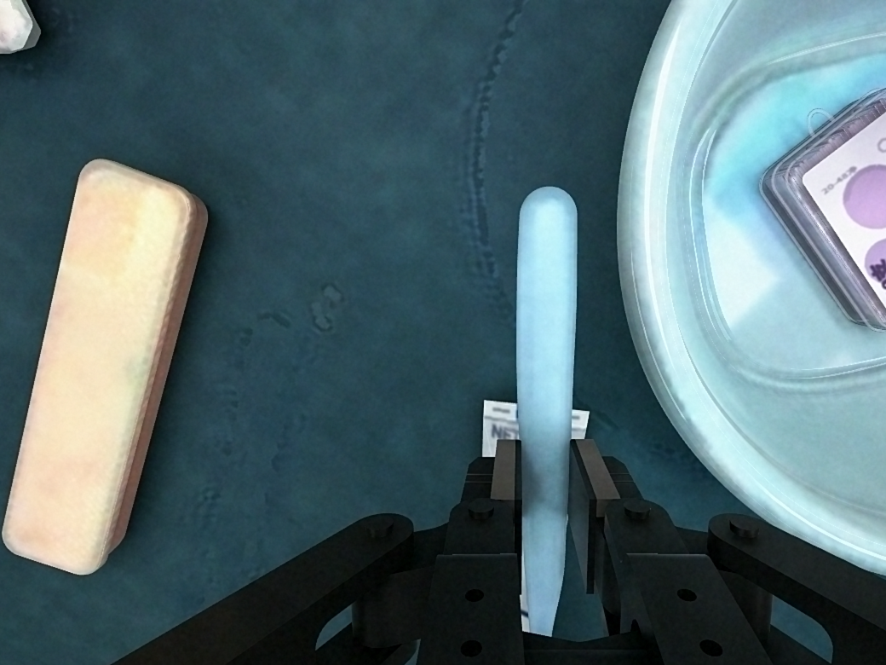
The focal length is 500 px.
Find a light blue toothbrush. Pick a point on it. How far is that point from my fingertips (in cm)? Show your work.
Where the fingertips would meet: pixel (545, 483), depth ≈ 13.6 cm
Light blue toothbrush: pixel (547, 402), depth ≈ 13.3 cm
Ahead = object depth - fingertip depth = 13.3 - 13.6 = -0.3 cm
Right of the fingertips ≈ 0.0 cm
Down from the fingertips ≈ -2.2 cm
Straight-line distance = √(ahead² + right² + down²) = √((-0.3)² + 0.0² + (-2.2)²) = 2.2 cm
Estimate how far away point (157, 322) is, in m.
0.24
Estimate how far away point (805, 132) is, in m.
0.24
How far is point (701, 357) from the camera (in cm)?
23.9
